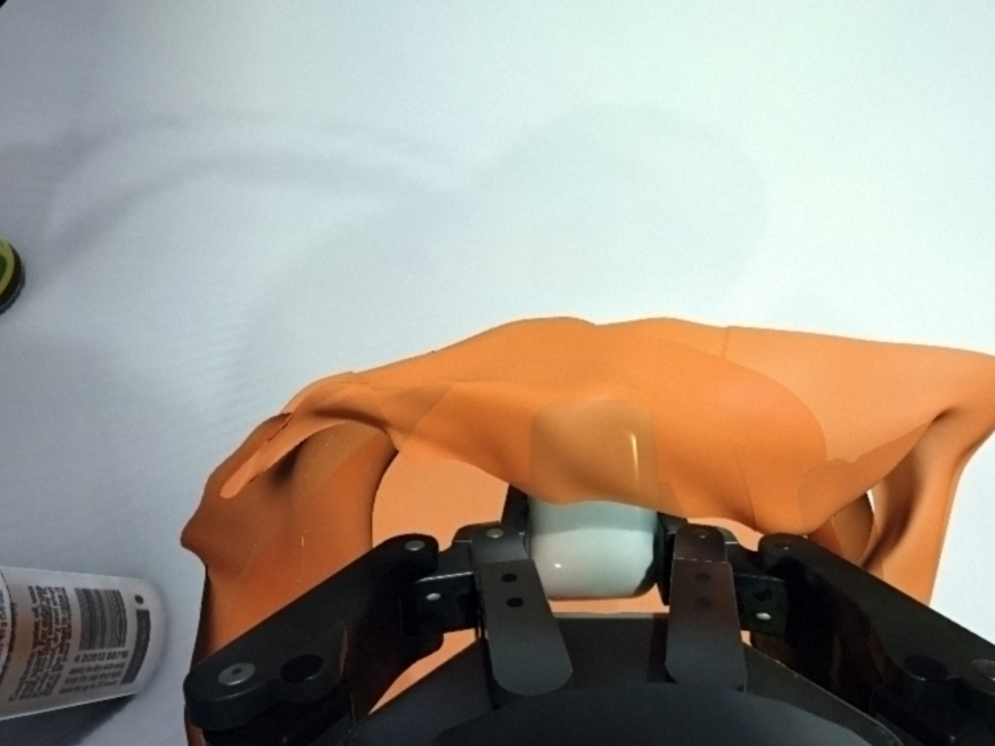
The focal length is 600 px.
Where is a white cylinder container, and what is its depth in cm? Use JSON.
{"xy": [61, 635], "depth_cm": 19.8}
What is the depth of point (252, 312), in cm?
29.6
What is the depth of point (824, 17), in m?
0.355
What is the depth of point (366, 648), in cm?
11.9
